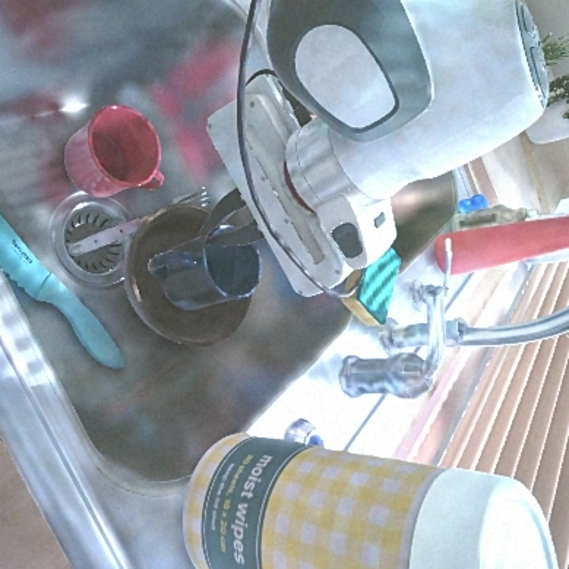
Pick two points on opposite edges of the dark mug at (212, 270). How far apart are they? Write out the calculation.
True size ≈ 12.3 cm
Edges: (164, 292), (257, 250)
Apparent size = √((257 − 164)² + (292 − 250)²) = 102 px
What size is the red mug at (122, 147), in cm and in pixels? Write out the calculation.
True size ≈ 11.0 cm
Edges: (64, 157), (159, 142)
Apparent size = √((159 − 64)² + (157 − 142)²) = 96 px
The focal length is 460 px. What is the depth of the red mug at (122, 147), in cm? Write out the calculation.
Depth = focal length × true size / apparent size = 460 × 11.0 / 96 = 52.7 cm
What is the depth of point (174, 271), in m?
0.54
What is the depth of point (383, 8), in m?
0.25
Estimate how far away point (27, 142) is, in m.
0.51
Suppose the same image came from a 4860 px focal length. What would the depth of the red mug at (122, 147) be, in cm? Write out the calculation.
Depth = focal length × true size / apparent size = 4860 × 11.0 / 96 = 556.9 cm
